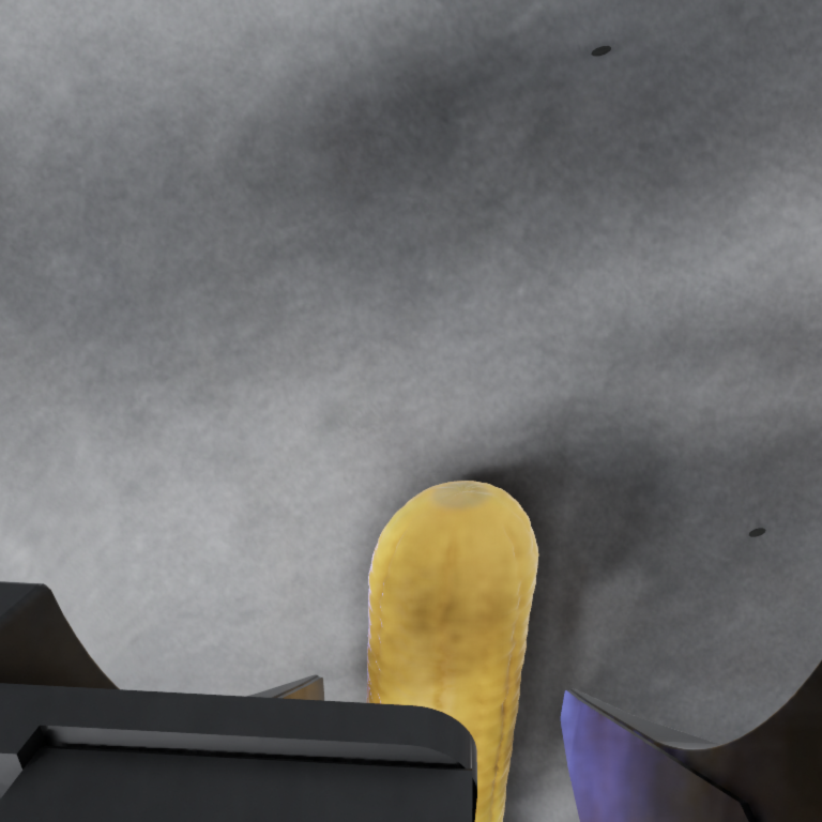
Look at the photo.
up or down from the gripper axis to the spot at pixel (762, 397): up
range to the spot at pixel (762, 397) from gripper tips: 12.4 cm
